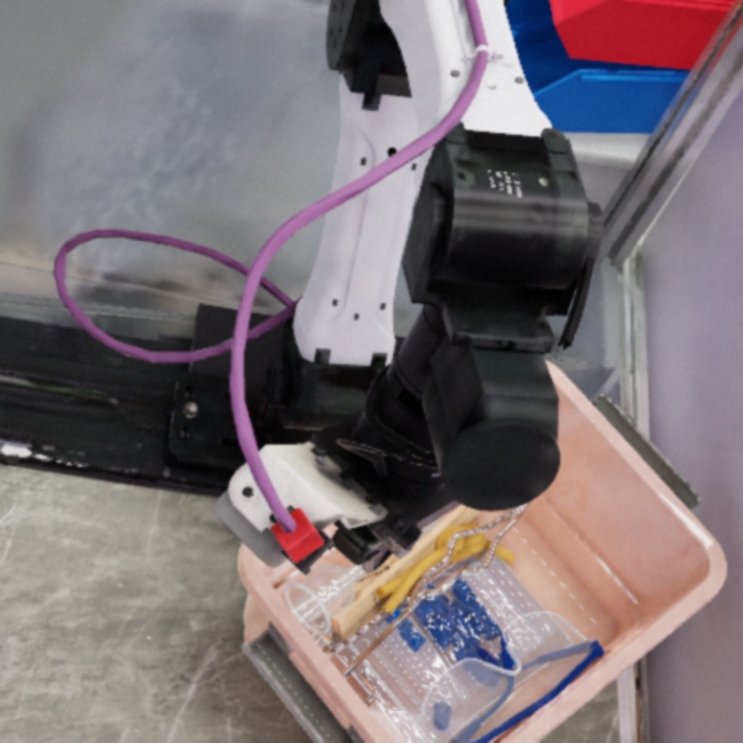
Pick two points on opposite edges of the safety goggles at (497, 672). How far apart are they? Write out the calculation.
Real size ≈ 5.7 cm
Edges: (479, 648), (529, 715)
Apparent size = √((529 - 479)² + (715 - 648)²) = 84 px
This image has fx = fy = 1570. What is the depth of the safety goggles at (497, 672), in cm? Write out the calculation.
Depth = focal length · real size / apparent size = 1570 · 5.7 / 84 = 106.5 cm
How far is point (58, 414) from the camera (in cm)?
120.3
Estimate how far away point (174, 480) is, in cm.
119.2
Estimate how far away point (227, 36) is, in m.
1.44
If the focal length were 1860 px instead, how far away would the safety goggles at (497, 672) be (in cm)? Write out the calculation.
Depth = focal length · real size / apparent size = 1860 · 5.7 / 84 = 126.2 cm
